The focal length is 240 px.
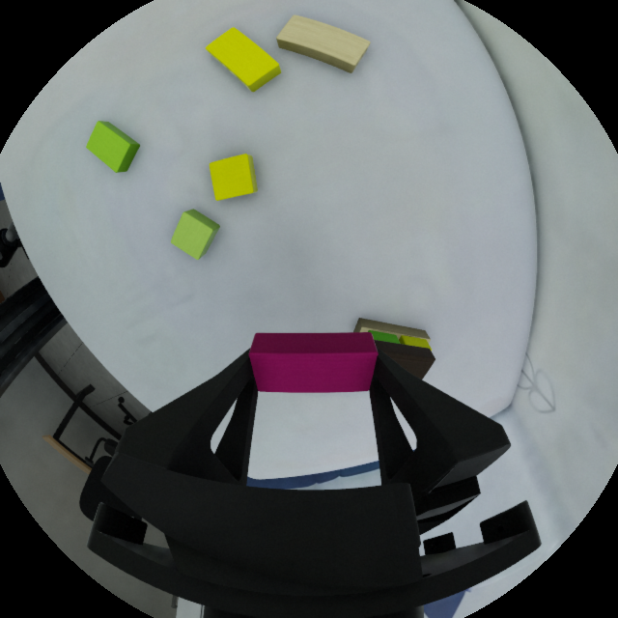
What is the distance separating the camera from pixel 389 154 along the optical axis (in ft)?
0.454

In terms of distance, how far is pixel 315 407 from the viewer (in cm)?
27.8

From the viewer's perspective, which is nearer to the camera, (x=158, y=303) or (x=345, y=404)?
(x=158, y=303)

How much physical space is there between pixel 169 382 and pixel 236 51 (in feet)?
1.144

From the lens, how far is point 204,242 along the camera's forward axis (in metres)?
0.158

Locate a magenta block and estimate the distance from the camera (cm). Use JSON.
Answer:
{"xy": [273, 366], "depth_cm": 10.2}

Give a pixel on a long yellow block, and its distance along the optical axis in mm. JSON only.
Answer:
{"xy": [245, 67], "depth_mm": 93}

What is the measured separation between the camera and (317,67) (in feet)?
0.342

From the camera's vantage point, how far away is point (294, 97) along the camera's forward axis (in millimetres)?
118

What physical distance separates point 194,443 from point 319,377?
0.215 feet

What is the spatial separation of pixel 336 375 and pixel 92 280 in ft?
0.907

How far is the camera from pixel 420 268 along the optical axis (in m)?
0.184

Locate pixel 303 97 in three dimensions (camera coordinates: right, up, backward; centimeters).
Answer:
(-0.4, 14.5, -11.8)

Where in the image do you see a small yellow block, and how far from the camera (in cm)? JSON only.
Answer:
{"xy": [232, 182], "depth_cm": 13.8}

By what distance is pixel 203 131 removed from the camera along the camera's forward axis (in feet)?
0.421

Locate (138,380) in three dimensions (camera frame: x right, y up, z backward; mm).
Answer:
(-243, -103, -269)

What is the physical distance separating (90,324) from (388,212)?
0.365 meters

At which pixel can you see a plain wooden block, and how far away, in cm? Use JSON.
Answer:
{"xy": [326, 44], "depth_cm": 8.5}

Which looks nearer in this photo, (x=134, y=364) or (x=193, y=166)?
(x=193, y=166)

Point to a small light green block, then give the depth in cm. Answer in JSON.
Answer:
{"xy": [189, 238], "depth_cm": 15.5}

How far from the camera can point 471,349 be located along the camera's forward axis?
232mm

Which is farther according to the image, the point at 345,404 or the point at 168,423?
the point at 345,404
